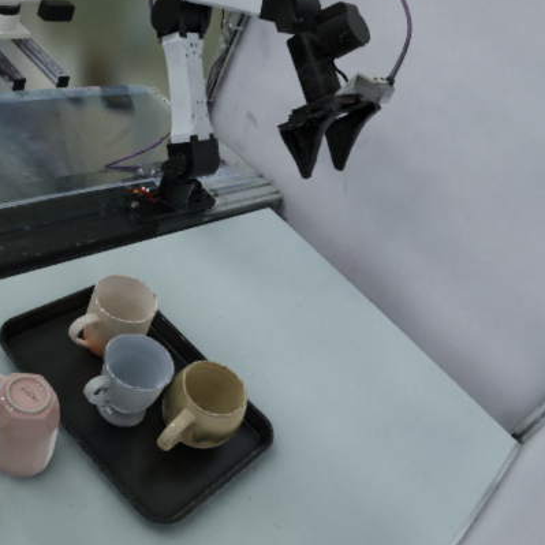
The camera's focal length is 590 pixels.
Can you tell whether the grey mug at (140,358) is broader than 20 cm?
no
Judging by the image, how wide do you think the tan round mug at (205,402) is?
Something like 10.1 cm.
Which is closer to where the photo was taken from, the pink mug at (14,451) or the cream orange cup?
The pink mug, I think.
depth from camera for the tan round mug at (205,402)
About 76.8 cm.
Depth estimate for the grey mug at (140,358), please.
Its depth is about 72.0 cm.
